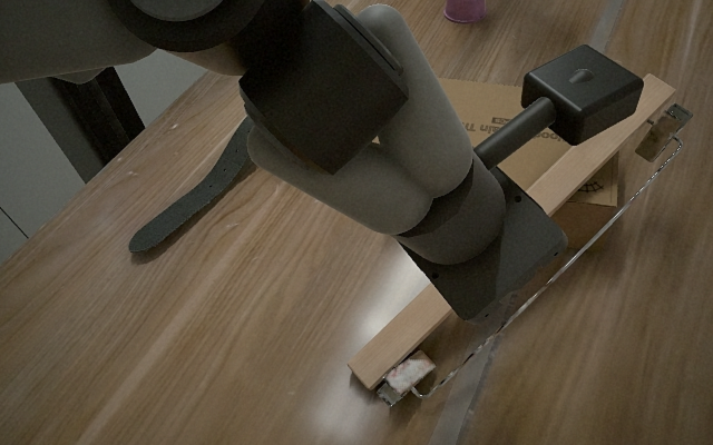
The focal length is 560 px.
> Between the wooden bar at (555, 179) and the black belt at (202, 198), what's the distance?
35.6 cm.
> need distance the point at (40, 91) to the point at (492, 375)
73.6 cm.
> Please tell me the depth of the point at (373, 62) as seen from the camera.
20.6 cm.
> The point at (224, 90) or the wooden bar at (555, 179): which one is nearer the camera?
The wooden bar at (555, 179).
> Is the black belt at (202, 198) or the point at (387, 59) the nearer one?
The point at (387, 59).
